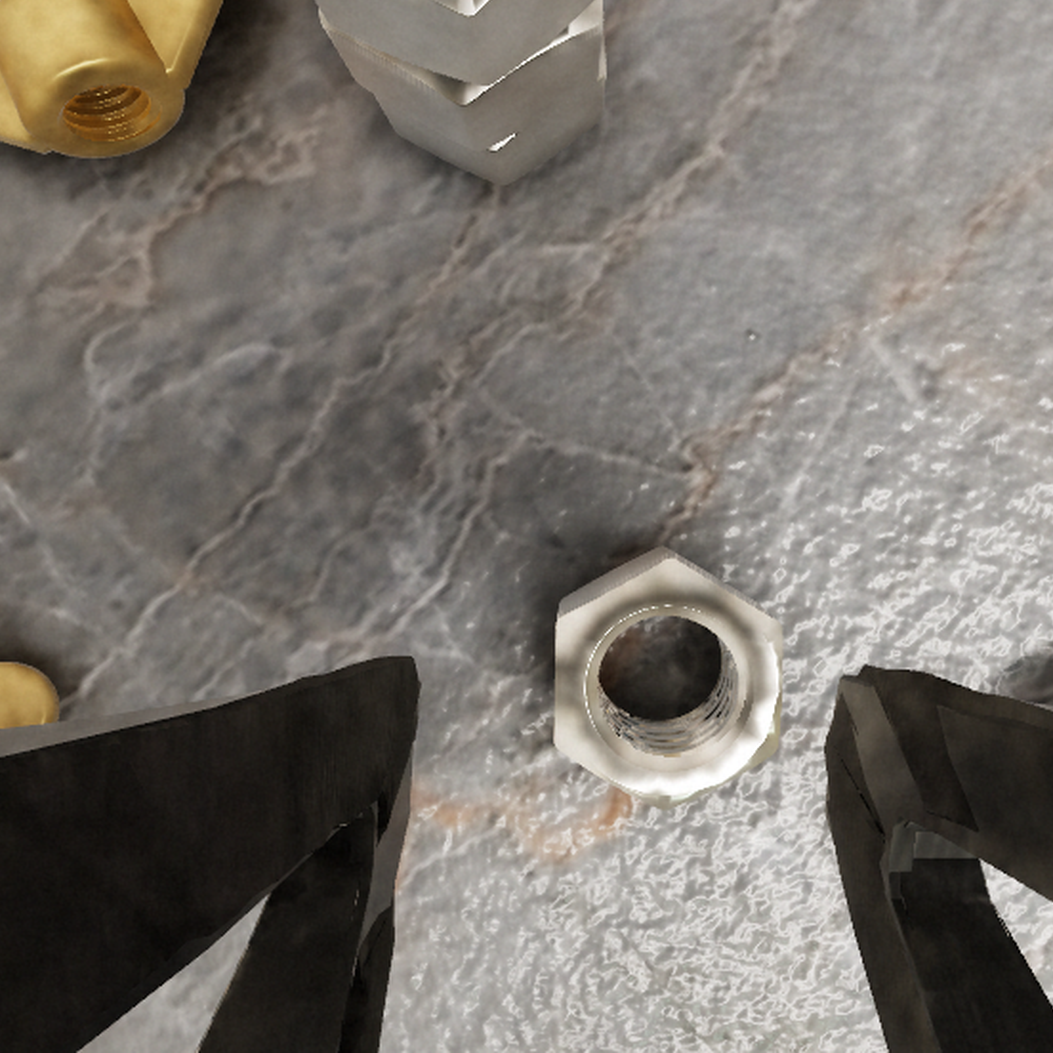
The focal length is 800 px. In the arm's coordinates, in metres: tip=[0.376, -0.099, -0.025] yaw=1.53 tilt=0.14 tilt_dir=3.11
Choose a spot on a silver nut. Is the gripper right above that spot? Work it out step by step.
Silver nut: at (708, 741)
Going straight down, the gripper lands at: (616, 675)
Gap right in the picture ≈ 0.009 m
Gap up in the picture ≈ -0.005 m
Picture right, in the arm's axes = (cos(yaw), sin(yaw)) = (cos(1.53), sin(1.53)) = (0.041, 0.999)
Picture up, in the arm's axes = (-sin(yaw), cos(yaw)) = (-0.999, 0.041)
Move = gap right × picture right + gap up × picture up = 0.009 × (0.041, 0.999) + (-0.005) × (-0.999, 0.041) = (0.005, 0.009) m
Target = tip + move = (0.376, -0.099) + (0.005, 0.009) = (0.381, -0.090) m
Distance to move = √(0.005² + 0.009²) = 0.010 m
Lined up (within 0.02 m)? 0.010 < 0.02, so yes
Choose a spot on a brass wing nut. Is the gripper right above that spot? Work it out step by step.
Brass wing nut: at (136, 54)
Going straight down, the gripper lands at: (616, 675)
Gap right in the picture ≈ -0.048 m
Gap up in the picture ≈ 0.065 m
Picture right, in the arm's axes = (cos(yaw), sin(yaw)) = (cos(1.53), sin(1.53)) = (0.041, 0.999)
Picture up, in the arm's axes = (-sin(yaw), cos(yaw)) = (-0.999, 0.041)
Move = gap right × picture right + gap up × picture up = -0.048 × (0.041, 0.999) + 0.065 × (-0.999, 0.041) = (-0.067, -0.045) m
Target = tip + move = (0.376, -0.099) + (-0.067, -0.045) = (0.309, -0.144) m
Distance to move = √((-0.067)² + (-0.045)²) = 0.081 m
Lined up (within 0.02 m)? 0.081 ≥ 0.02, so no
